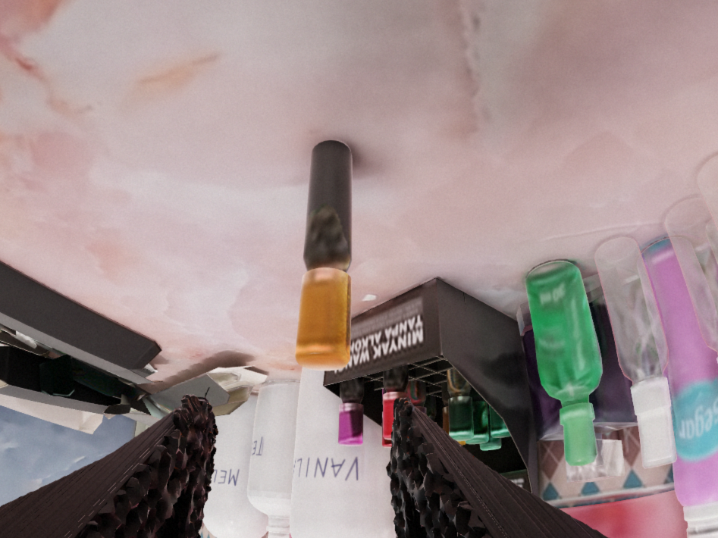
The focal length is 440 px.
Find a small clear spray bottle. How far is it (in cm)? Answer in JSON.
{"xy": [623, 258], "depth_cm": 18.8}
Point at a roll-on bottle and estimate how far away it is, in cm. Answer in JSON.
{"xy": [315, 312], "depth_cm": 12.8}
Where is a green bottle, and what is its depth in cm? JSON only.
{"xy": [562, 296], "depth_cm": 21.0}
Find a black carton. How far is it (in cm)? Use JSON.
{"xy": [43, 323], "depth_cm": 30.7}
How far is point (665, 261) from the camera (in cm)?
18.5
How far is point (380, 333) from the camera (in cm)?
27.1
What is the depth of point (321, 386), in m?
0.346
